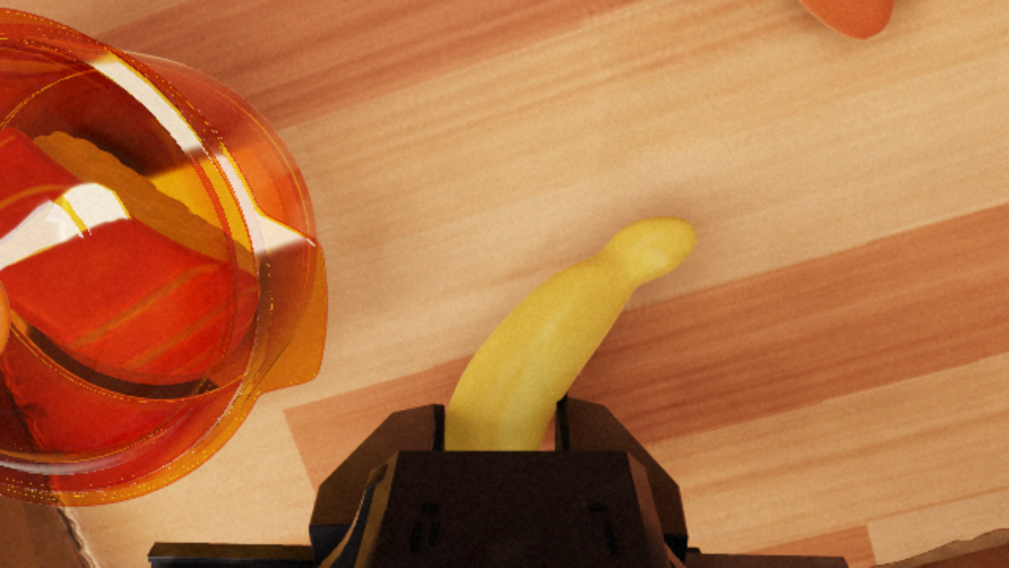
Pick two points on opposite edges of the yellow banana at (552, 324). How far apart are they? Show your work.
Physical span ≈ 1.5 cm
Edges: (522, 301), (591, 354)
Span in pixels = √((591 - 522)² + (354 - 301)²) = 87 px
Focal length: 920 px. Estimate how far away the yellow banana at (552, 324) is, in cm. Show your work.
Depth = focal length · physical span / span in pixels = 920 · 1.5 / 87 = 15.9 cm
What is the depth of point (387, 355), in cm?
20.1
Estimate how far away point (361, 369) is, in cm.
20.2
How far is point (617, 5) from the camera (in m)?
0.178
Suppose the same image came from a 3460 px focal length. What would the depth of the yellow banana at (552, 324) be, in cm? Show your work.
Depth = focal length · physical span / span in pixels = 3460 · 1.5 / 87 = 59.7 cm
